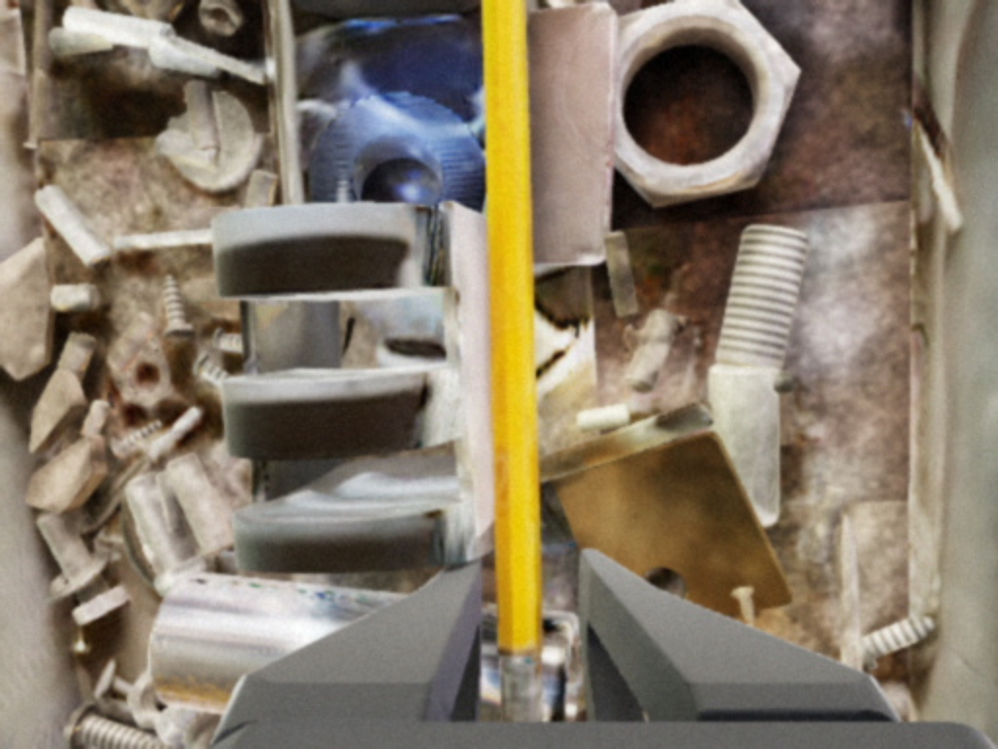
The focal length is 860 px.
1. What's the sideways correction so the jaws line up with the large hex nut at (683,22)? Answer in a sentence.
It's 29 mm right.
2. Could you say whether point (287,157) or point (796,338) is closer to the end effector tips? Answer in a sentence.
It would be point (796,338).
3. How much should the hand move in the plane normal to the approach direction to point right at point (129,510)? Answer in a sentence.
Aligning the claw with point (129,510) in the end effector's frame takes 94 mm left and 11 mm down.
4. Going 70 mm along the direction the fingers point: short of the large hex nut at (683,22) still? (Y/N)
N.
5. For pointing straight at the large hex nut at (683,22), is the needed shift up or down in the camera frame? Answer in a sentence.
It has to go up to point at the large hex nut at (683,22).
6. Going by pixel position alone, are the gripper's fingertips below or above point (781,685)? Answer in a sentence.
In the shot, the gripper's fingertips are above point (781,685).
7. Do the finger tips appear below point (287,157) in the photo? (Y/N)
Y.
